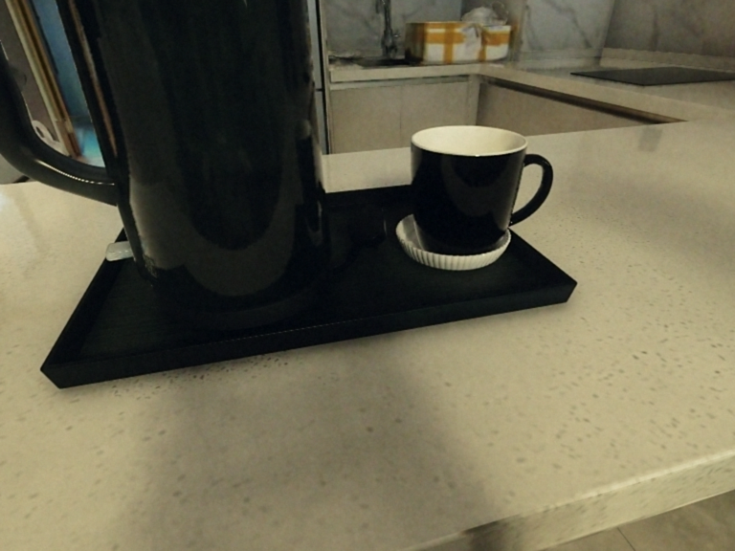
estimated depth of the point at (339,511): 19.2 centimetres
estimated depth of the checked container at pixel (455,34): 184.1 centimetres
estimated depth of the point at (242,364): 27.4 centimetres
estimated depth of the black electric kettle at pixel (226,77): 22.2 centimetres
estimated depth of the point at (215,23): 20.9 centimetres
